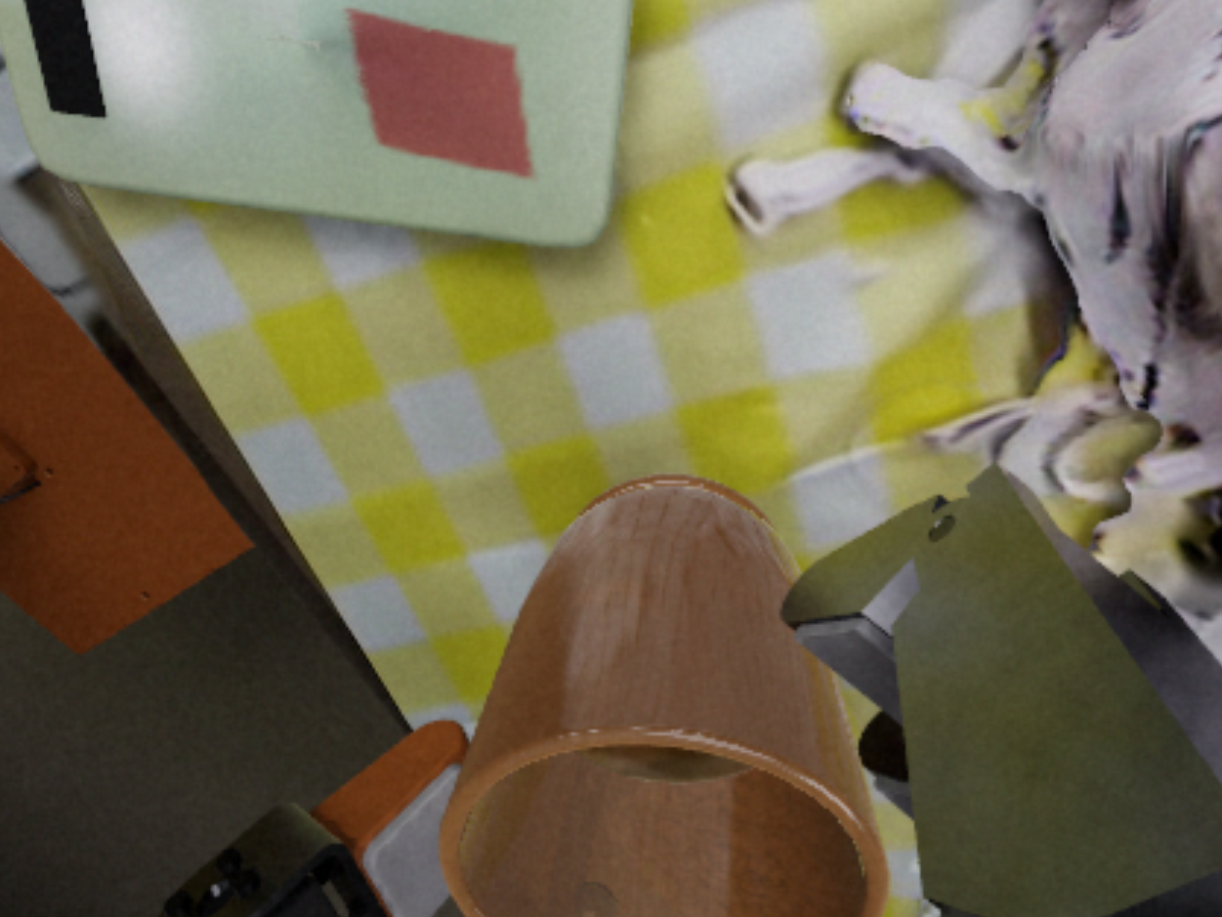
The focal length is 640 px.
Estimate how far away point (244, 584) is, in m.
1.196
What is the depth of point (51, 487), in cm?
74.3
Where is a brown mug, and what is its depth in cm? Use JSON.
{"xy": [748, 833], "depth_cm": 14.9}
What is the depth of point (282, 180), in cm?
16.6
